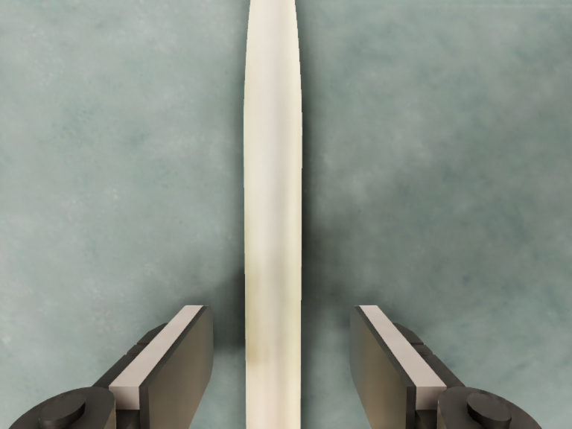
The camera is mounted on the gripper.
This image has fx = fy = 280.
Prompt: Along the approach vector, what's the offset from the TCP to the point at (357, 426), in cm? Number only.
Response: 1.2

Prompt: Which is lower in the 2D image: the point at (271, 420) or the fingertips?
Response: The point at (271, 420).

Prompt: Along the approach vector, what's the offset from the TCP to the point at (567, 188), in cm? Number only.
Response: 1.2

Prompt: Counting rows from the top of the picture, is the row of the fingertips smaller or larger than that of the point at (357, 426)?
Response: Smaller.

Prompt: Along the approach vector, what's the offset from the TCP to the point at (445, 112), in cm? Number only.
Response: 1.2

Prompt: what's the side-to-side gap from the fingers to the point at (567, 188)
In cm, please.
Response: right 9.0

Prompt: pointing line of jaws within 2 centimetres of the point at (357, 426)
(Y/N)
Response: N.

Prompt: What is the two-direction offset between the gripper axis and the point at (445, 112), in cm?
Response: right 5.0 and up 6.8

